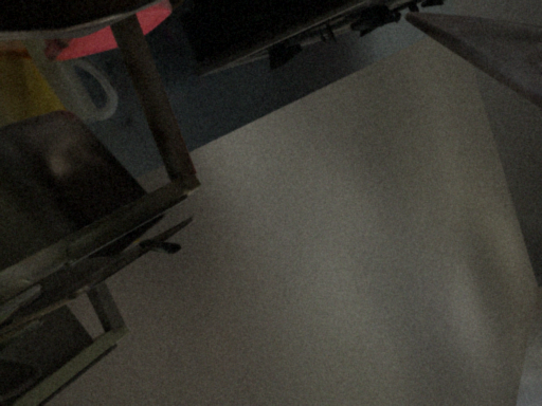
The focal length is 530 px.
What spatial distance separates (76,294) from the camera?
30.5cm

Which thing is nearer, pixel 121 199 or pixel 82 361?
pixel 121 199

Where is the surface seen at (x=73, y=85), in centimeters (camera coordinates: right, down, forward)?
(-24.1, -14.4, 65.1)

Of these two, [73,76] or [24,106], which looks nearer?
[24,106]

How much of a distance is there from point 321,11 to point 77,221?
18.60 inches

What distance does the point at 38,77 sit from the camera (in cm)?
53.3

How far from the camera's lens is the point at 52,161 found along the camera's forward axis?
1.118 feet

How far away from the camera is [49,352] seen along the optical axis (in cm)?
48.0

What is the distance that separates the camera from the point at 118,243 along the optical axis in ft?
1.420

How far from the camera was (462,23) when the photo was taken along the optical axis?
310mm

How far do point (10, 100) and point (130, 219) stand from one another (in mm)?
277

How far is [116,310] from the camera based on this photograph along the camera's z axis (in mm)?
518

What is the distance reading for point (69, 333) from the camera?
500 millimetres

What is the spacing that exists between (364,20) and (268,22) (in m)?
0.164

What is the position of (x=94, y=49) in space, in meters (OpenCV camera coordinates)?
(-0.170, -0.148, 0.514)

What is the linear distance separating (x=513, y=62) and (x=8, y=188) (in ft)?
0.998

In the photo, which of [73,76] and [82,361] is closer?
[82,361]
